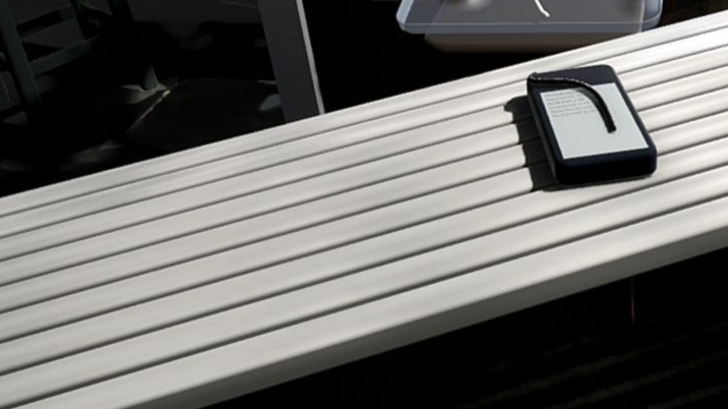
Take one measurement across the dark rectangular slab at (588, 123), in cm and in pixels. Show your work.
Physical size ≈ 7.6 cm
Endpoints: (542, 139), (635, 108)
Apparent size = √((635 - 542)² + (139 - 108)²) = 98 px
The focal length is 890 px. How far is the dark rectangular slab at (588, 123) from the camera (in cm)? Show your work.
Distance = focal length · physical size / apparent size = 890 · 7.6 / 98 = 69.0 cm
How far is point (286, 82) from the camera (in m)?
1.022
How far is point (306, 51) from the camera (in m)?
1.002
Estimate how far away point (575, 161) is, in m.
0.631
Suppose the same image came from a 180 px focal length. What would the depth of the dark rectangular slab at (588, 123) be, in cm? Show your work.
Distance = focal length · physical size / apparent size = 180 · 7.6 / 98 = 14.0 cm
